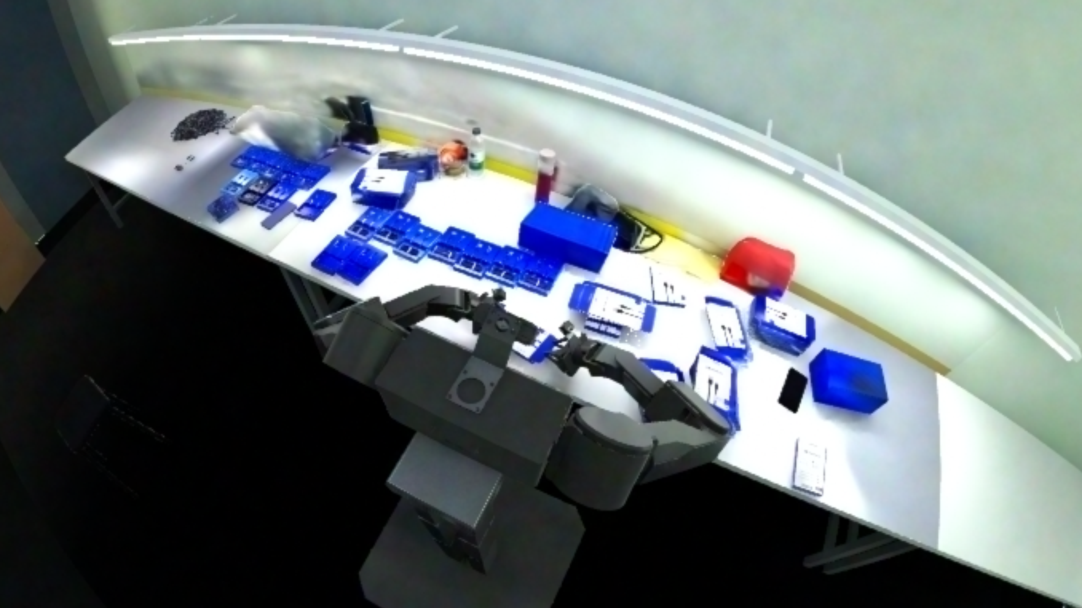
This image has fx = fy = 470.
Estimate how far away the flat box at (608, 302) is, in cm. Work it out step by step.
True size ~ 22.4 cm
Edge pixels: (581, 293), (655, 318)
Size in pixels = sqrt((655 - 581)**2 + (318 - 293)**2) = 78 px
Distance from the camera = focal length * true size / size in pixels = 470 * 22.4 / 78 = 135.0 cm
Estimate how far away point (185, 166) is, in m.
1.61
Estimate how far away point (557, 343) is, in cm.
125.8
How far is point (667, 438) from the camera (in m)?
0.75
